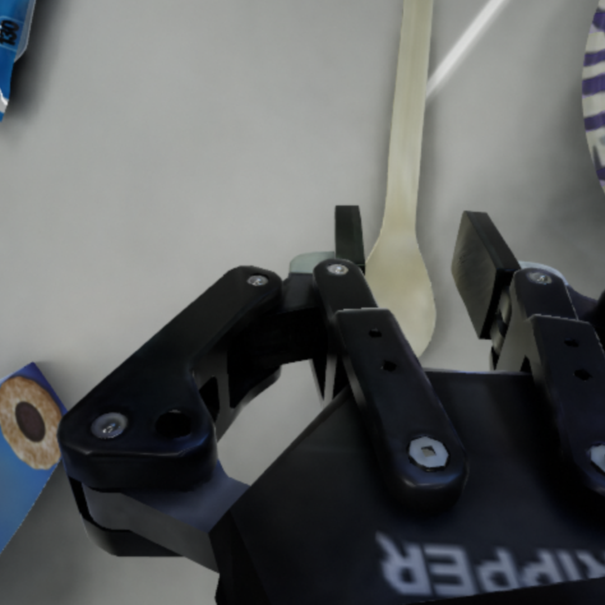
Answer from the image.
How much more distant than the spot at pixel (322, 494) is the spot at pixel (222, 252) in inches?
5.7 inches

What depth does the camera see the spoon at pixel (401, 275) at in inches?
8.6 inches

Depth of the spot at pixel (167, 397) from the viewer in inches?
3.4 inches

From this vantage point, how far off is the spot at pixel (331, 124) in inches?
8.2 inches

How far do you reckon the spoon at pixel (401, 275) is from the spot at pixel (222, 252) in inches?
2.9 inches

